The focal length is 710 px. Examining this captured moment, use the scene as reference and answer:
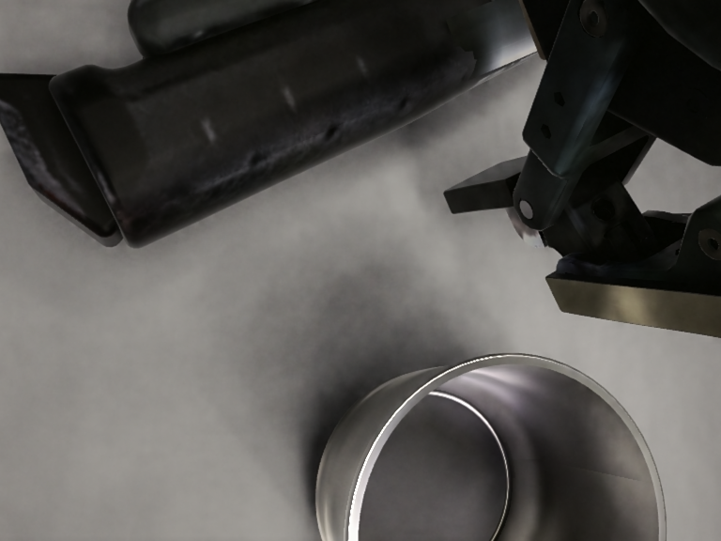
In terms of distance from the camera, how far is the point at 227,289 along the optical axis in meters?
0.208

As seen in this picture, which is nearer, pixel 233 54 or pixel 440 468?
pixel 233 54

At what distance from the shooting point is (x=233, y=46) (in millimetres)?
175

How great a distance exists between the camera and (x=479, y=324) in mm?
226

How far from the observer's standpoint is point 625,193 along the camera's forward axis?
156 millimetres

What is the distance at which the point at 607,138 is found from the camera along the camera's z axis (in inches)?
5.27

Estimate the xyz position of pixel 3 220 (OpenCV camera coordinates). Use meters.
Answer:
(-0.101, -0.014, 0.202)

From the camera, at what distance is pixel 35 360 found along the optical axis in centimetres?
19.8

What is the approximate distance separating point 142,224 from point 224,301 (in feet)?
0.145

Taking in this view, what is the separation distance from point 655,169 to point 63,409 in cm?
21.3

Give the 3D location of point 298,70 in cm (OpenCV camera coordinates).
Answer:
(-1.6, -5.0, 17.8)

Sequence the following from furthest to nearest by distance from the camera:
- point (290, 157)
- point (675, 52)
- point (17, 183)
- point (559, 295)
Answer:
point (17, 183)
point (290, 157)
point (559, 295)
point (675, 52)

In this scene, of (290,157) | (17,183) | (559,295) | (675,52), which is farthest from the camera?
(17,183)

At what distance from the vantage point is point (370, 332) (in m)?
0.216

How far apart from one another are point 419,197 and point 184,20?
90mm

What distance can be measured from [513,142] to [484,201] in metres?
0.068

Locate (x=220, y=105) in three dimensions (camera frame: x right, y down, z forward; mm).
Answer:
(-34, -40, 172)

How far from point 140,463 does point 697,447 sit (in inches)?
7.33

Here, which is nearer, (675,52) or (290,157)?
(675,52)

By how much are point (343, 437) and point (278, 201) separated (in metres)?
0.076

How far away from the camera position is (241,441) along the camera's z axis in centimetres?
20.3

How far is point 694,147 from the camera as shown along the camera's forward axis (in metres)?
0.109
